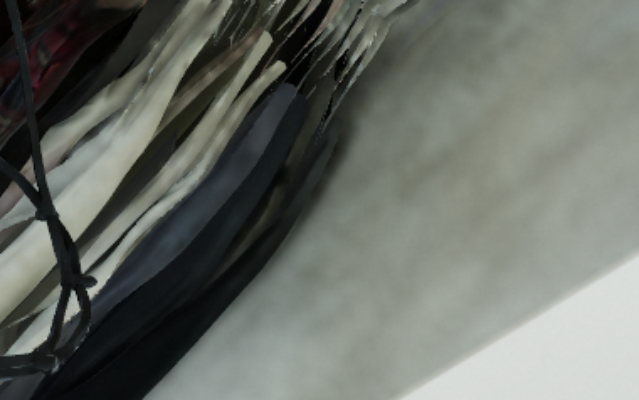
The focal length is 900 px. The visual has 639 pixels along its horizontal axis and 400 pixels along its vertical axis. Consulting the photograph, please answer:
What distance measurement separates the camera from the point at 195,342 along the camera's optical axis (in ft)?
2.15

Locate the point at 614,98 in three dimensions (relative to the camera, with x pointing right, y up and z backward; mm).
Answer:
(123, 43, -387)

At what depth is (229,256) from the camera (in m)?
0.64

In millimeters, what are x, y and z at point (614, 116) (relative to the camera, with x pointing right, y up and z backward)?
(120, 34, -376)

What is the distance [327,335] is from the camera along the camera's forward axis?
46.4 centimetres

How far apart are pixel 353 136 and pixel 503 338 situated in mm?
374

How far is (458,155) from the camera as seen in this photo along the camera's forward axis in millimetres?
488

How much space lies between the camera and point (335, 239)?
0.56 m

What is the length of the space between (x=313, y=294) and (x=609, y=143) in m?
0.21

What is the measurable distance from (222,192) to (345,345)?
0.22 m

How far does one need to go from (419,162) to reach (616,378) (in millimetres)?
221

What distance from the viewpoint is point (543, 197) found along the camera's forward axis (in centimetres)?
37.7

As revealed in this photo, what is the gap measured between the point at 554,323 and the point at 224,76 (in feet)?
1.61

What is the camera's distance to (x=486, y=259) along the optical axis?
0.38 m

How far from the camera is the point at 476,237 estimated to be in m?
0.40

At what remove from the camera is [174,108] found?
2.125ft

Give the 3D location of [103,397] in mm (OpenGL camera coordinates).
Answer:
(-162, -148, -667)
